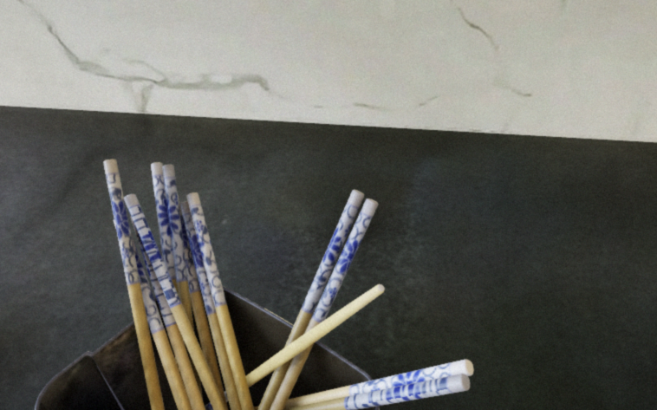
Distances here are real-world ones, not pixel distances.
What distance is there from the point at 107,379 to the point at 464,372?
20.1 centimetres

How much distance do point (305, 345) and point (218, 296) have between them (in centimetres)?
8.2

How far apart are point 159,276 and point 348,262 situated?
0.114m

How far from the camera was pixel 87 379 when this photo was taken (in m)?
0.277

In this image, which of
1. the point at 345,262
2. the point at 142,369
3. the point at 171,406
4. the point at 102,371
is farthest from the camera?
the point at 171,406

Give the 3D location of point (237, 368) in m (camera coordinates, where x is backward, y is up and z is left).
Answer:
(-0.289, -0.096, 0.053)

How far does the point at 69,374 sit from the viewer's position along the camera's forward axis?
266 millimetres

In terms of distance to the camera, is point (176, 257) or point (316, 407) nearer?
point (316, 407)

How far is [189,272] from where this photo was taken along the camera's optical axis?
301 millimetres

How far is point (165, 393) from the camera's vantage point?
1.074 feet

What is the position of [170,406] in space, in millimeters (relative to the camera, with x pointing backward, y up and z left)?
(-336, -137, 106)

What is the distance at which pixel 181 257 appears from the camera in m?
0.298

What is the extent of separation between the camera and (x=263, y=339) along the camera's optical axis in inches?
12.11

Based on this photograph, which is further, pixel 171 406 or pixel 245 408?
pixel 171 406

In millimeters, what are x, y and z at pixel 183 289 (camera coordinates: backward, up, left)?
(-296, -50, 86)

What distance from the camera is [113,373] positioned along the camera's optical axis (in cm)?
28.5

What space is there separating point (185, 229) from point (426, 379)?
0.561 ft

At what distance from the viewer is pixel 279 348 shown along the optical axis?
0.300 meters

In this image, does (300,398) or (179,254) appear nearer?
(300,398)

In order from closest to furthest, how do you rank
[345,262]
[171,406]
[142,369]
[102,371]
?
[345,262]
[102,371]
[142,369]
[171,406]

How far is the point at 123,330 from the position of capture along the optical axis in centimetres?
28.1

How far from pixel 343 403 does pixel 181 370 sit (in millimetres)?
100

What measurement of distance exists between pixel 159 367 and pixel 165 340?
41mm
